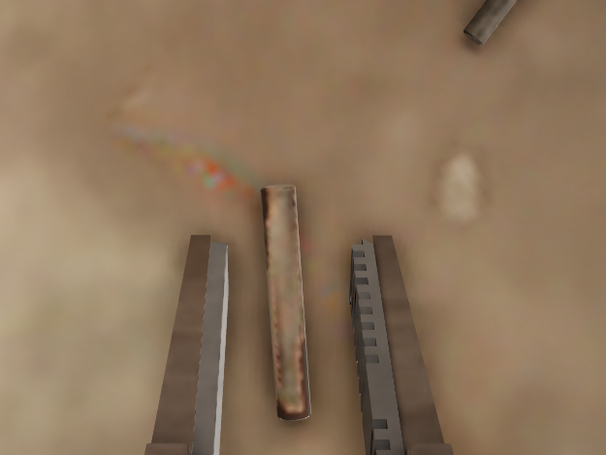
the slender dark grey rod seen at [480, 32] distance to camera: 181 mm
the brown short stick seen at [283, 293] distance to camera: 186 mm
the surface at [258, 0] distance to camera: 184 mm
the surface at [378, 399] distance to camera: 151 mm
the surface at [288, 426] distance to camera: 197 mm
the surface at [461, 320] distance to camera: 194 mm
